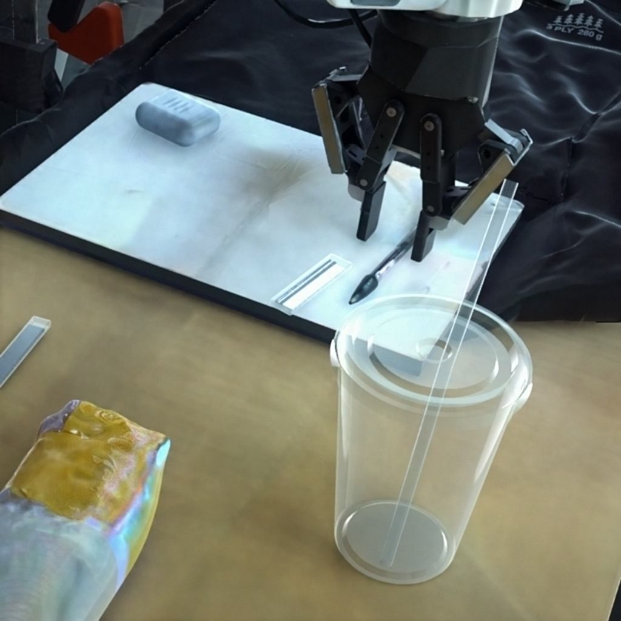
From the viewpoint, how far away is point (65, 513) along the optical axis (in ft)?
2.176

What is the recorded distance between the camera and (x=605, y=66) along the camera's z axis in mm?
1186

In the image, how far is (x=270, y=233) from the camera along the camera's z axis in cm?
95.0

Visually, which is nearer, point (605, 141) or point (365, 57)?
point (605, 141)

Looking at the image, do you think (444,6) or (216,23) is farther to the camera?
(216,23)

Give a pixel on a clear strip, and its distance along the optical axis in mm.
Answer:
(509, 186), 673 mm

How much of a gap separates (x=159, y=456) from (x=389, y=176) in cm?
37.2

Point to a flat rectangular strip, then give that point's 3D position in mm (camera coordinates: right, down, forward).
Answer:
[316,280], at (4, -19, 907)

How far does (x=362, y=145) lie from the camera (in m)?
0.939

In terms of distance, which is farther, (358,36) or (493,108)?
(358,36)

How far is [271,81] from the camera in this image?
112.5cm

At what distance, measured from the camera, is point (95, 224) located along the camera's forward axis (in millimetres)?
938

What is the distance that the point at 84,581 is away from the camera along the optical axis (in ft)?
2.121

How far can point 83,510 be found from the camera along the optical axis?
0.667m

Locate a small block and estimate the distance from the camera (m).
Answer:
(182, 124), 1.010 m

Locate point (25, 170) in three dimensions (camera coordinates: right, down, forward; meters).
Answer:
(-0.191, -0.094, 0.987)

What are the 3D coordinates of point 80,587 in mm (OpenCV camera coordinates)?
(-100, 121, 643)

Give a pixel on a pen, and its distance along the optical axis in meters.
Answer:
(367, 283), 0.903 meters

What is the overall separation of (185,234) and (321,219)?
0.305 ft

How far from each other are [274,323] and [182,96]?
224 millimetres

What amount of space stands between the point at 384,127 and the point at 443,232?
109mm
